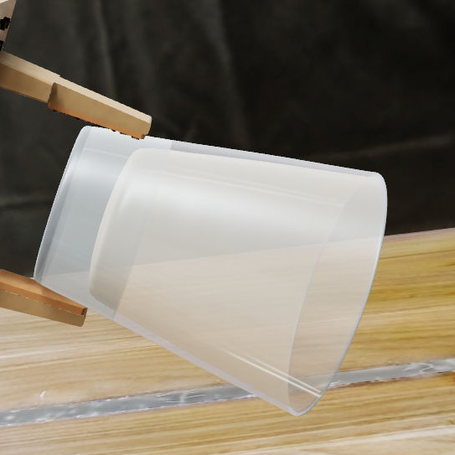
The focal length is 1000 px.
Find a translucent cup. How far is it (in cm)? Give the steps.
Pixel: (230, 264)
Edge pixels: (54, 200), (366, 304)
Size in pixels = √((366 - 54)² + (304 - 200)²) = 329 px
Real size ≈ 10.7 cm
Depth = focal length × real size / size in pixels = 1000 × 10.7 / 329 = 32.5 cm
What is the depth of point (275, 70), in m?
0.845
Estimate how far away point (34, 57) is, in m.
0.835
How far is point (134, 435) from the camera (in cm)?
62.7
